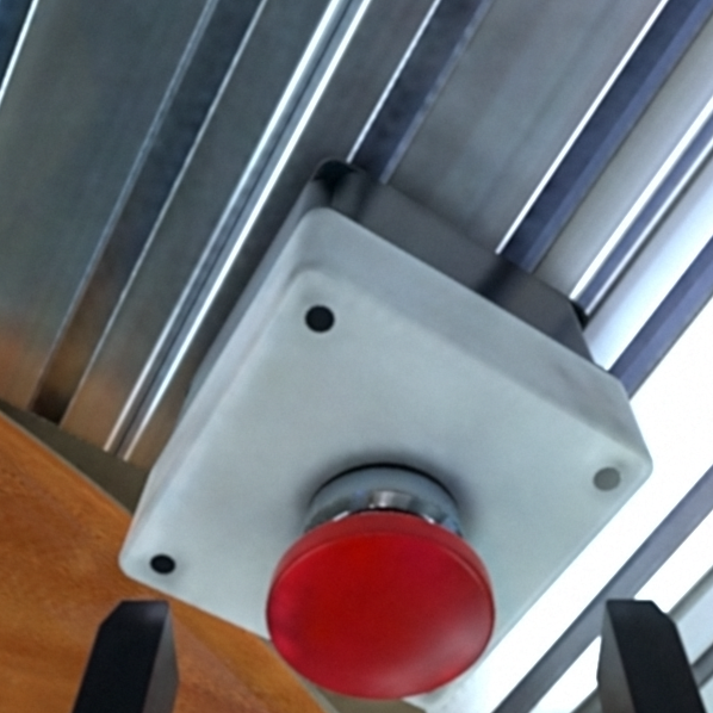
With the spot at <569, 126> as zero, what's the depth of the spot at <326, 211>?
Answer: My estimate is -33mm.
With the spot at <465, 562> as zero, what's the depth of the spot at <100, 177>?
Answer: My estimate is 73mm.
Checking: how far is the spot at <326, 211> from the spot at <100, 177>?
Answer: They're about 67mm apart.
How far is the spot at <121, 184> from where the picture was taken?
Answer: Somewhere near 208mm.
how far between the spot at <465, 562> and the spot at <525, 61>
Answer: ~111mm
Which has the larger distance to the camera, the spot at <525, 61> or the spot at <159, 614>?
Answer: That would be the spot at <525, 61>.
